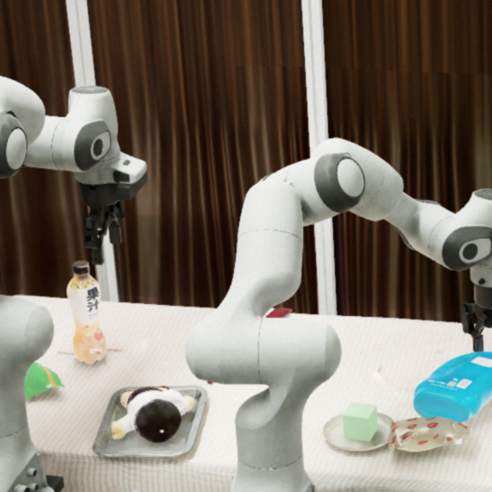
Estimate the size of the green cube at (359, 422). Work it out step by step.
Physical size ~ 6.7 cm
Opposite edges: (358, 439), (362, 404)
Size in the image = sqrt((362 - 358)**2 + (439 - 404)**2) = 35 px
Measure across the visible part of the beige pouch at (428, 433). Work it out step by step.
Physical size ~ 14.7 cm
Opposite edges: (388, 435), (469, 432)
Size in the image = sqrt((469 - 388)**2 + (435 - 432)**2) = 81 px
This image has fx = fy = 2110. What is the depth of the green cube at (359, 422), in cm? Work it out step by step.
Distance from the camera = focal length * physical size / size in the image = 2110 * 6.7 / 35 = 403.9 cm
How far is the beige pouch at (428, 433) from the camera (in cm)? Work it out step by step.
Distance from the camera = focal length * physical size / size in the image = 2110 * 14.7 / 81 = 382.9 cm
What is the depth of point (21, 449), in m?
3.656
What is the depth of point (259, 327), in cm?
344.0
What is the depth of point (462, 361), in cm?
405.4
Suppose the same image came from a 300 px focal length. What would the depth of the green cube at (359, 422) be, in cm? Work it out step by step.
Distance from the camera = focal length * physical size / size in the image = 300 * 6.7 / 35 = 57.4 cm
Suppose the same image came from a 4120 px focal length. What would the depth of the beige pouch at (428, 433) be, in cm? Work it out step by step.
Distance from the camera = focal length * physical size / size in the image = 4120 * 14.7 / 81 = 747.7 cm
